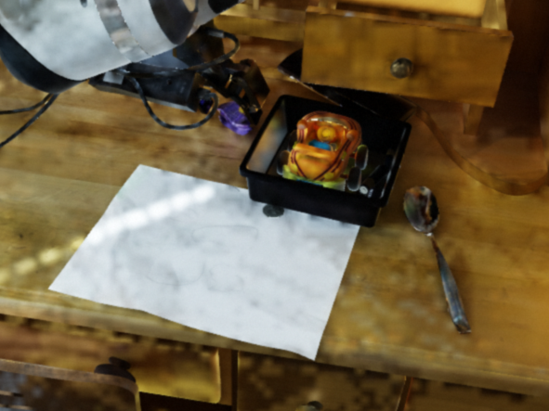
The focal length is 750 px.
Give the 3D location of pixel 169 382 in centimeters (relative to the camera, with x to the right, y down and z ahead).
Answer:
(-11.7, 19.8, 84.3)

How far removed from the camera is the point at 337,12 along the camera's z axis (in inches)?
29.17

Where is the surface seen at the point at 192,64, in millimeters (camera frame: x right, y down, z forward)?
(-90, -155, 840)

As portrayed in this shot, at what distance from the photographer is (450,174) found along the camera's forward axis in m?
0.936

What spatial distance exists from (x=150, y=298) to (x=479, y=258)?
1.180 ft

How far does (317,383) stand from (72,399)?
0.245 m

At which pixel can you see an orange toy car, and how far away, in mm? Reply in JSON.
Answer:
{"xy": [325, 158], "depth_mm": 836}

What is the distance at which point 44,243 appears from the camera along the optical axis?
2.694ft

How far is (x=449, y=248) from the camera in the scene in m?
0.837

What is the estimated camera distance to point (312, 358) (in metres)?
0.714

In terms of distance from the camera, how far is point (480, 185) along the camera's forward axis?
92.3cm

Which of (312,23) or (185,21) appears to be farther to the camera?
(312,23)

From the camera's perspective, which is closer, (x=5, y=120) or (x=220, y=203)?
(x=220, y=203)

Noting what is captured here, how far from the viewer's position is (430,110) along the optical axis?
1007 mm

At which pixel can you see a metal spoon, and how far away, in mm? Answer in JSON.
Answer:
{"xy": [414, 211], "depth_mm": 876}

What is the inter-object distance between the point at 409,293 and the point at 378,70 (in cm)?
23.2

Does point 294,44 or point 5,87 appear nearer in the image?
point 5,87

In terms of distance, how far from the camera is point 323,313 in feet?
2.481

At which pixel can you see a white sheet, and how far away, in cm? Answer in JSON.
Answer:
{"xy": [218, 230], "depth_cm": 83.7}

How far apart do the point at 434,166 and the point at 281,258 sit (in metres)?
0.260
